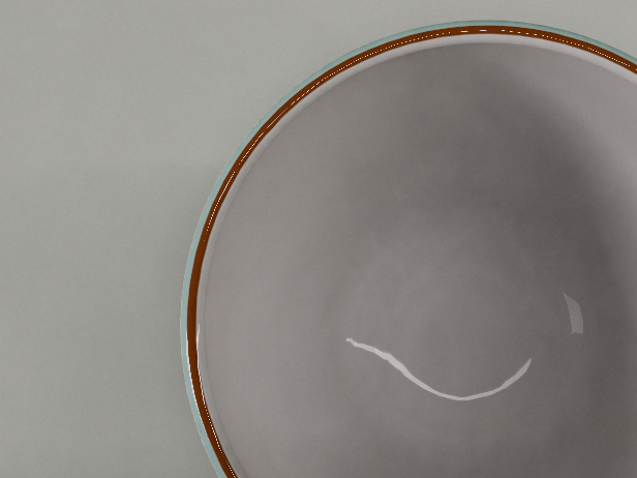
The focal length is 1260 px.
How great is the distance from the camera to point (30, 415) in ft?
0.742

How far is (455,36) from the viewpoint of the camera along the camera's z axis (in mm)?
152

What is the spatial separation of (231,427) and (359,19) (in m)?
0.100

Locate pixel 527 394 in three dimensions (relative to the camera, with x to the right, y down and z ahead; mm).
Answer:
(35, 26, 213)

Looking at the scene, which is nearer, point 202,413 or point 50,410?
point 202,413

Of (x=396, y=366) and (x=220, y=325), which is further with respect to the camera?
(x=396, y=366)

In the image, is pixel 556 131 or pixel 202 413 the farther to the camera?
pixel 556 131

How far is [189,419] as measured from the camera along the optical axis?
224 millimetres

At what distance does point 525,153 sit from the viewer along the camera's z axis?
19.7 centimetres

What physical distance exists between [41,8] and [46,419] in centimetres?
7.5

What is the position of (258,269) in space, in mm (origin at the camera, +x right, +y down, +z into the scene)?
(-9, 4, 183)

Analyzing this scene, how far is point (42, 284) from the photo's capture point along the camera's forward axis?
0.229 meters

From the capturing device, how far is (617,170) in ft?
0.603

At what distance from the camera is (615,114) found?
16.5cm

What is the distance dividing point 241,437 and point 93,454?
7.4 cm

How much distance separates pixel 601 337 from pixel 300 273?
0.052 meters

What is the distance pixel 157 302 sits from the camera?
0.227m
